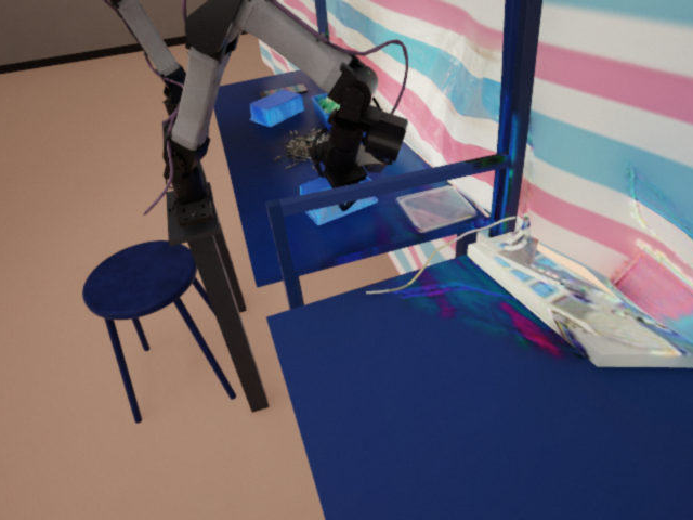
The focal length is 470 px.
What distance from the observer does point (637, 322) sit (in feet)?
2.172

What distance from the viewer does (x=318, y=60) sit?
72.5 centimetres

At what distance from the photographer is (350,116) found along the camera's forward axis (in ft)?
2.496

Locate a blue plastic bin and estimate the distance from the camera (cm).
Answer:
[282, 109], 135.5 cm

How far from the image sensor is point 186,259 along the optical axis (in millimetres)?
1353

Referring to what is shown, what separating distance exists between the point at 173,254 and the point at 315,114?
1.943 ft

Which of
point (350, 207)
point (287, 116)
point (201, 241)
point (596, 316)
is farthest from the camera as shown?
point (287, 116)

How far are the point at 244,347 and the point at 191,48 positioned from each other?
787 millimetres

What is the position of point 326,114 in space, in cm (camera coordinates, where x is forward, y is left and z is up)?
(124.6, 5.4, 39.0)

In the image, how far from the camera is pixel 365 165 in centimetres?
91.9

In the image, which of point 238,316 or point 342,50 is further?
point 238,316

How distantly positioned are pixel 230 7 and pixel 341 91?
0.669 feet

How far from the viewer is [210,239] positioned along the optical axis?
3.427 ft

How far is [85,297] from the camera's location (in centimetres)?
126.1

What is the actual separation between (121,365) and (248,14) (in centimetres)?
106.9

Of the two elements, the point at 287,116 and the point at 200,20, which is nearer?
the point at 200,20

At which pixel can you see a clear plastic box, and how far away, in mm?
(435, 204), 960 mm

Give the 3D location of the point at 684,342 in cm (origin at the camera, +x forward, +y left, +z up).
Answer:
(63.0, -45.1, -11.0)

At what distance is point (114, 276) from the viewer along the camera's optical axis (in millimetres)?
1318
